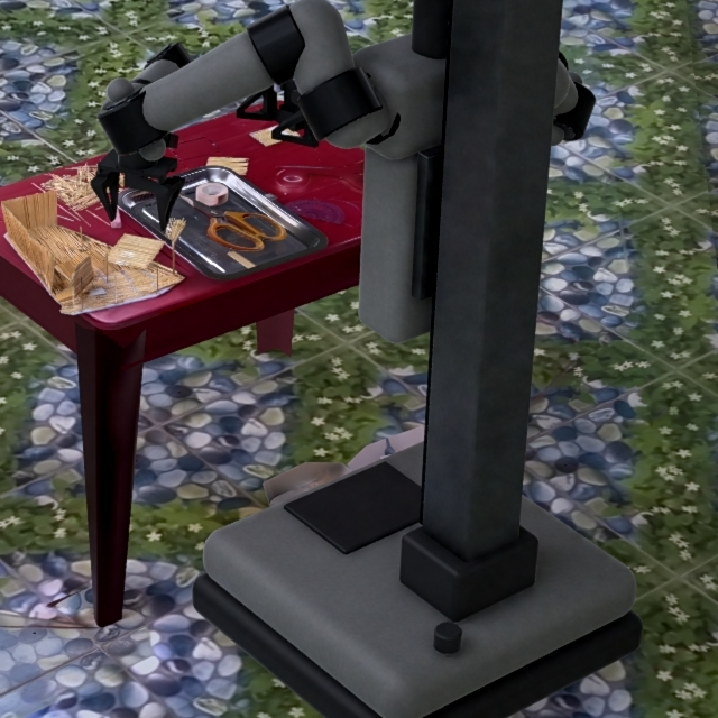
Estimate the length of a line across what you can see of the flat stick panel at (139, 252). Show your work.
True span ≈ 6.6 cm
Edges: (113, 247), (155, 255)
Apparent span = √((155 − 113)² + (255 − 247)²) = 43 px
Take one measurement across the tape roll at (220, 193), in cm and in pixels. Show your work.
True span ≈ 4.8 cm
Edges: (196, 194), (227, 194)
Apparent span = 227 − 196 = 31 px
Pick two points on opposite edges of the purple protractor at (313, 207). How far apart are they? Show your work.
True span ≈ 9.4 cm
Edges: (288, 202), (345, 215)
Apparent span = √((345 − 288)² + (215 − 202)²) = 58 px
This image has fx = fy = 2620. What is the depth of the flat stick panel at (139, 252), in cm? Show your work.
Depth = focal length × true span ÷ apparent span = 2620 × 6.6 ÷ 43 = 402.1 cm
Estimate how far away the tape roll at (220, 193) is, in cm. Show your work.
Depth = focal length × true span ÷ apparent span = 2620 × 4.8 ÷ 31 = 405.7 cm
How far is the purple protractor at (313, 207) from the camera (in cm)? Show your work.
Depth = focal length × true span ÷ apparent span = 2620 × 9.4 ÷ 58 = 424.6 cm
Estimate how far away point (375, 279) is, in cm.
355.0
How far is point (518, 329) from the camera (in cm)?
350.0
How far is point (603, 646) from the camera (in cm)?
380.3
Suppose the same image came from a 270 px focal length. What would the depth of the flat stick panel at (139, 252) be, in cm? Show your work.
Depth = focal length × true span ÷ apparent span = 270 × 6.6 ÷ 43 = 41.4 cm
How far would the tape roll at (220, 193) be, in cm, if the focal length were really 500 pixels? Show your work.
Depth = focal length × true span ÷ apparent span = 500 × 4.8 ÷ 31 = 77.4 cm
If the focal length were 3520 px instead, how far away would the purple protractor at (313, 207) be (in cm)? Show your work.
Depth = focal length × true span ÷ apparent span = 3520 × 9.4 ÷ 58 = 570.5 cm
